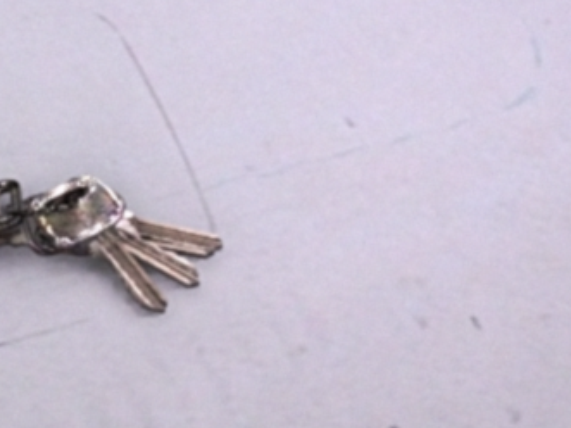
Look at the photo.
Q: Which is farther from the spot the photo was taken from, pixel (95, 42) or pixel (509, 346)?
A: pixel (95, 42)
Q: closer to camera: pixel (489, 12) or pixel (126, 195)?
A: pixel (126, 195)
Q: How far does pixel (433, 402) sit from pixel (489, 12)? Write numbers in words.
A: one hundred seventy millimetres
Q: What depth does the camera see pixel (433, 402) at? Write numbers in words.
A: three hundred seventy-seven millimetres
